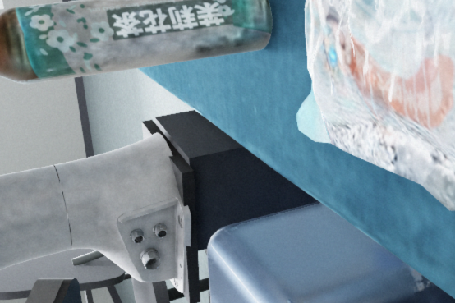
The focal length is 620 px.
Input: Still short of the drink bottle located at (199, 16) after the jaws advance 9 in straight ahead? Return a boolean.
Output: true
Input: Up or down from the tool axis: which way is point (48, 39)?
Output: In the gripper's frame, pointing straight at point (48, 39) requires the gripper to move down.
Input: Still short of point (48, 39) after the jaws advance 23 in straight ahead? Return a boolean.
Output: false
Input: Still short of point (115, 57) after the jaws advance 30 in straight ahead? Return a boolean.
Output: false
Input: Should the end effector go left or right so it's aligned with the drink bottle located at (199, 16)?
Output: Left, no doubt.
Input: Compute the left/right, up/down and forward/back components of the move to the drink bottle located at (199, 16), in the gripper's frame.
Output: Shift 1.8 in left, 1.0 in down and 13.5 in forward.
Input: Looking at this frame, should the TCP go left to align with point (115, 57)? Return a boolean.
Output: true
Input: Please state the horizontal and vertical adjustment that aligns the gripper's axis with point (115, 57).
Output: Aligning the claw with point (115, 57) in the gripper's own frame takes 4.0 in left and 1.8 in down.
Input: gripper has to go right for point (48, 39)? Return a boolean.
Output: false
